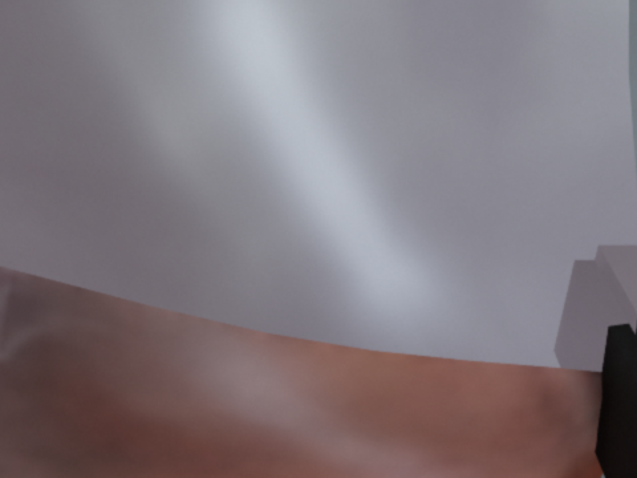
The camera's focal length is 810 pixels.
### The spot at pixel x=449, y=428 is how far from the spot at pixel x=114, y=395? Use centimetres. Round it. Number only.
3

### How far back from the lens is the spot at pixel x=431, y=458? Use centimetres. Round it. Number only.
7

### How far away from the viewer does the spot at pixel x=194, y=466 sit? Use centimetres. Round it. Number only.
6

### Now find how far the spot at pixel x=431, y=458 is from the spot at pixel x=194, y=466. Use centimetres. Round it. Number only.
2

